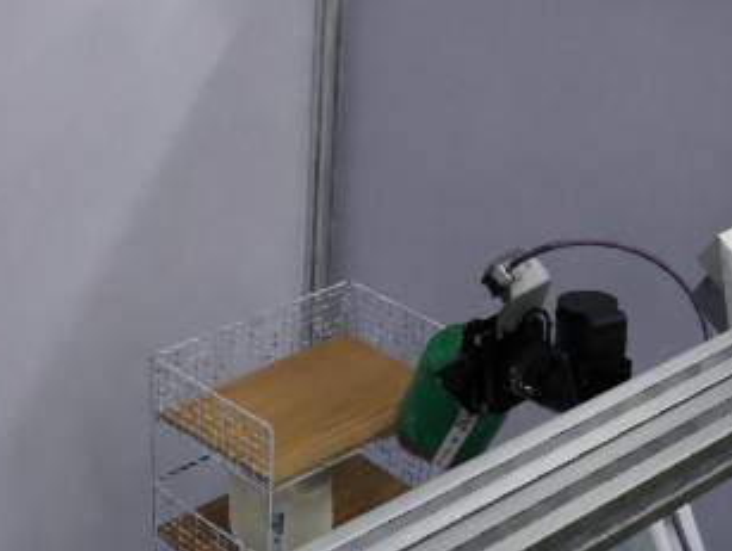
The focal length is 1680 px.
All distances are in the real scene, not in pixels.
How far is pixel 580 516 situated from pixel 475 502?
0.069 m

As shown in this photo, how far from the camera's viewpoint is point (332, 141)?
84.07 inches

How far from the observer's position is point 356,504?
1996 mm

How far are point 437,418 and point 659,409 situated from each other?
914mm

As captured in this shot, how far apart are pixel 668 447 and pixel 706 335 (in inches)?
32.51

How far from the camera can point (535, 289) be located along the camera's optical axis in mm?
1622

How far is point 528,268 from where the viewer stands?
5.338ft

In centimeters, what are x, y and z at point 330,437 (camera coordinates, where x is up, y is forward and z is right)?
(-17.6, 181.9, -3.9)

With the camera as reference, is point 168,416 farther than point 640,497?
Yes

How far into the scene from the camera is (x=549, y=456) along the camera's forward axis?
31.43 inches

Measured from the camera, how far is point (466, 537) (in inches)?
27.01

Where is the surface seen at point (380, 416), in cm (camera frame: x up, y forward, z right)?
(-15.6, 186.6, 1.6)

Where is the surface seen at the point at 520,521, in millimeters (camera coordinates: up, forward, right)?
(-104, 711, 65)

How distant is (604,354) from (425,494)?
31.68 inches

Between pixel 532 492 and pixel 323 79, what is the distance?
141.2 centimetres

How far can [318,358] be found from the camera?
6.484ft

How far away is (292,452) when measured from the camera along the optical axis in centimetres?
178.9

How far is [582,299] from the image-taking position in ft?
5.165

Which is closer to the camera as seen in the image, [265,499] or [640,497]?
[640,497]

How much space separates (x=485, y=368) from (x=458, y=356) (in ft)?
0.135
